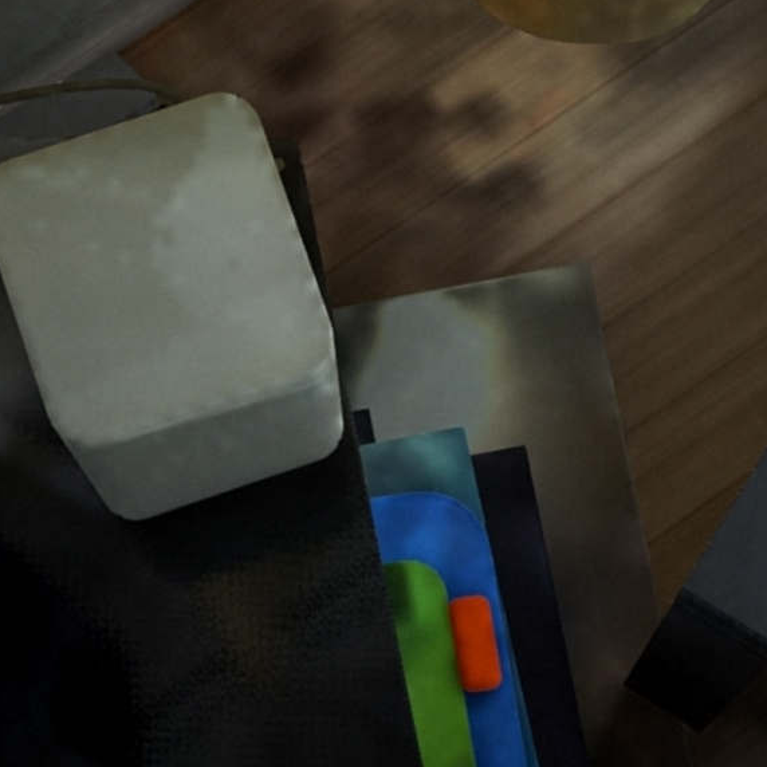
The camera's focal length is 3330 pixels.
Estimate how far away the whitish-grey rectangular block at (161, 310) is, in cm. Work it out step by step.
Physical span ≈ 9.8 cm
Edge pixels: (28, 355), (309, 261)
Span in the image = sqrt((309 - 28)^2 + (355 - 261)^2) = 296 px
Depth = focal length * physical span / span in the image = 3330 * 9.8 / 296 = 110.3 cm
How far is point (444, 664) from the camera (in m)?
1.41
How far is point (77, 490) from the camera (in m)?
1.30
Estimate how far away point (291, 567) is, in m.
1.29
